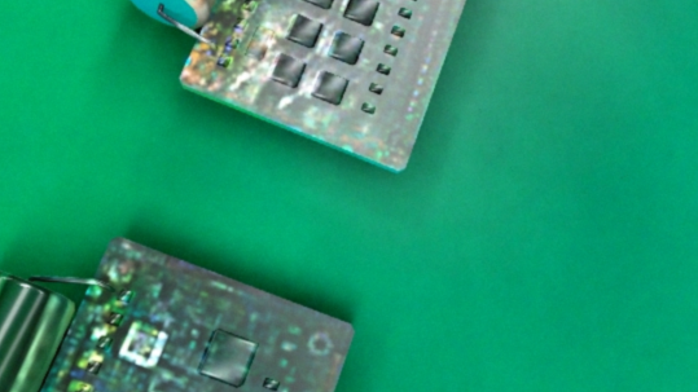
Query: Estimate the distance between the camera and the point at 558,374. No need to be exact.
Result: 5 inches
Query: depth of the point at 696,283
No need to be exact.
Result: 6 inches
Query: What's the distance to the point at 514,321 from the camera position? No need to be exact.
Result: 5 inches
